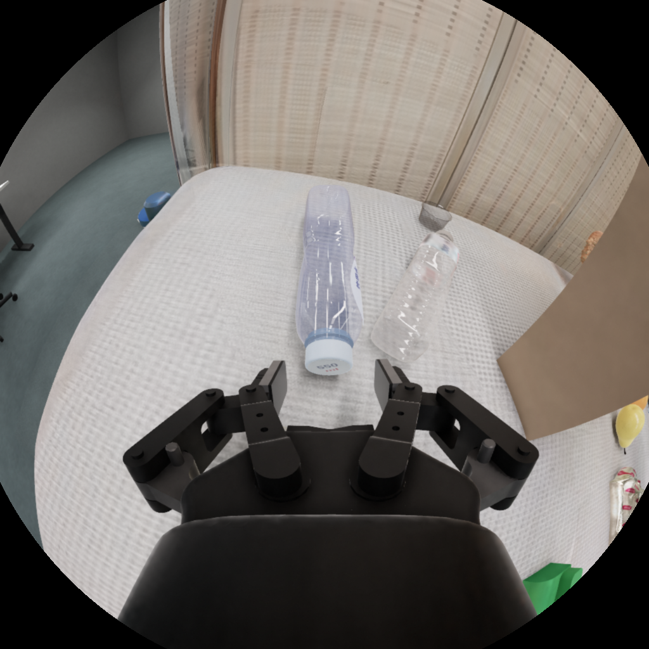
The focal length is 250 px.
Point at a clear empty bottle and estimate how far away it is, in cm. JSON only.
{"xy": [427, 277], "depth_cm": 22.2}
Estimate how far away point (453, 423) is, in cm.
9.8
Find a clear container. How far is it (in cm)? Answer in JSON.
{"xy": [436, 220], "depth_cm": 34.6}
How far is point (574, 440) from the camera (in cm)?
19.7
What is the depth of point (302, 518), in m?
0.02
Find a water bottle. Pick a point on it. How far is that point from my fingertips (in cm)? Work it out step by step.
Where the fingertips would meet: at (330, 376), depth: about 15.0 cm
Water bottle: at (324, 258), depth: about 20.6 cm
Ahead = object depth - fingertip depth = 20.6 - 15.0 = 5.6 cm
Right of the fingertips: about -0.4 cm
Down from the fingertips: about -8.8 cm
Straight-line distance = sqrt(ahead^2 + right^2 + down^2) = sqrt(5.6^2 + (-0.4)^2 + (-8.8)^2) = 10.4 cm
